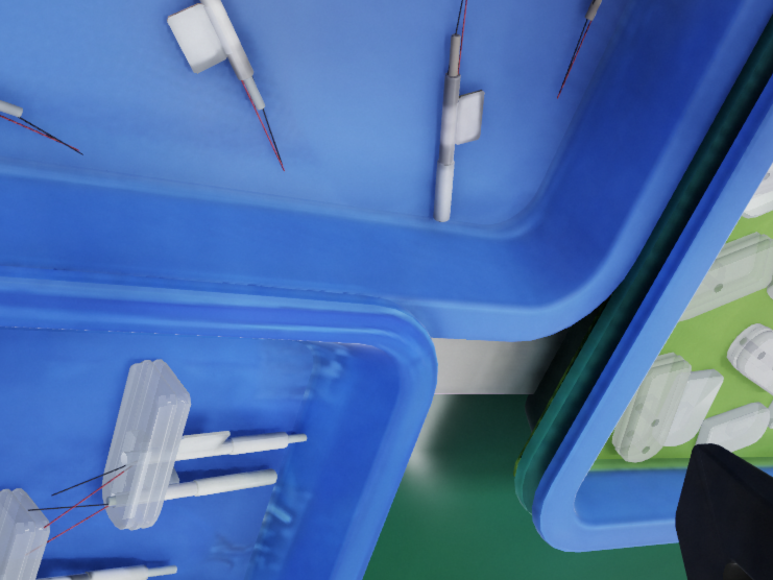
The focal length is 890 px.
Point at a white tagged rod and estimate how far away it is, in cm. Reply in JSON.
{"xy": [216, 37], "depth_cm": 21.8}
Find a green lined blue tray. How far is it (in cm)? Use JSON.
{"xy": [616, 507], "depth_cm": 35.4}
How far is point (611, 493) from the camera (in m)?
0.358
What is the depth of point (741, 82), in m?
0.267
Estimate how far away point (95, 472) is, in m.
0.263
